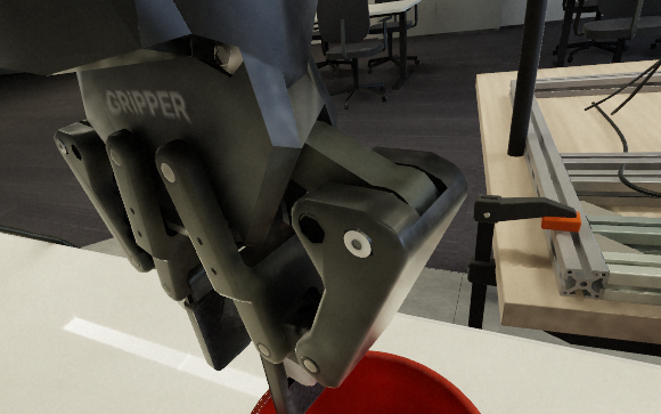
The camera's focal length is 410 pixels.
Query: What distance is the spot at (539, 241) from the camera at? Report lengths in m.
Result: About 0.546 meters.
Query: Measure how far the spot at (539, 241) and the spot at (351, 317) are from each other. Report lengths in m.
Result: About 0.533 meters.
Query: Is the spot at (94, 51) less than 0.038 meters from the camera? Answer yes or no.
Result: No.
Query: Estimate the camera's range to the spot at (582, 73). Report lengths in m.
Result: About 1.150 meters.
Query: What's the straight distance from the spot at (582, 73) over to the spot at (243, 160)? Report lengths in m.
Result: About 1.303 meters.
